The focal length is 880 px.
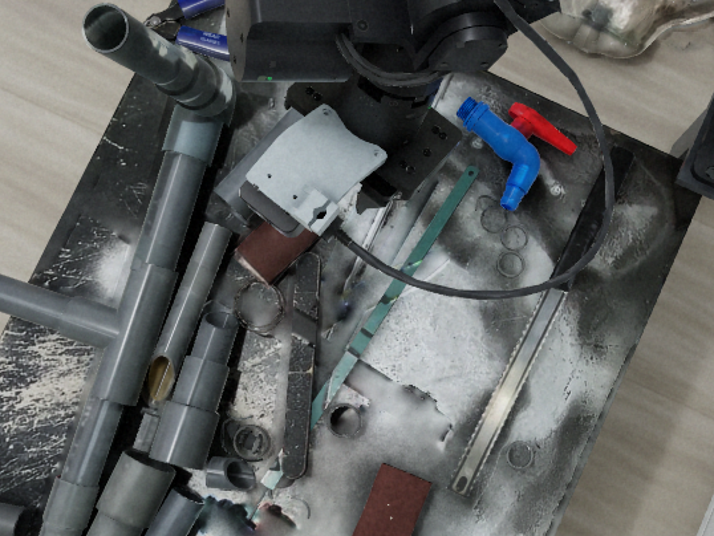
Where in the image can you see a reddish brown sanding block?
[393,511]

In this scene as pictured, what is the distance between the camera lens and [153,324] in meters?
0.689

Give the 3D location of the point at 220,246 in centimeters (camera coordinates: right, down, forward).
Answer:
(-10.4, -1.6, 70.4)

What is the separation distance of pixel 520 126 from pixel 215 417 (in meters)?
0.326

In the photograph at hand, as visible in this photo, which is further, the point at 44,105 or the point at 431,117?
the point at 44,105

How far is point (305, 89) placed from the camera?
570 millimetres

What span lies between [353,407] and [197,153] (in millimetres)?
229

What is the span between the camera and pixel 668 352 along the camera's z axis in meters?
0.929

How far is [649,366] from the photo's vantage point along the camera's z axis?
0.929 m

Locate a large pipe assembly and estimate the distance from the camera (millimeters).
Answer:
(178, 197), 696 millimeters

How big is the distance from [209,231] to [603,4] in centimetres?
53.2

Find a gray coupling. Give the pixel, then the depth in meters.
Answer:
(136, 486), 0.658 meters

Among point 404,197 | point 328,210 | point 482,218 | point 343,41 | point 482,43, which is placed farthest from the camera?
point 482,218

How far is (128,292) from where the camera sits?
2.261 ft

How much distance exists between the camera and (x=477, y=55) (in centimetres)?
43.0

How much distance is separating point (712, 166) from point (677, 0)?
1.178 ft

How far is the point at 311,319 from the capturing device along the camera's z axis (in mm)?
700

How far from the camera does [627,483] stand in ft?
2.991

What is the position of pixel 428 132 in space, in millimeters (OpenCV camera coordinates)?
(47, -88, 578)

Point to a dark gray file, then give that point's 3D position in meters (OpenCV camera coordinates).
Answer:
[304,324], at (-0.040, 0.045, 0.700)

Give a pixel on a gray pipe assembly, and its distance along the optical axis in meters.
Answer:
(216, 336), 0.682 meters
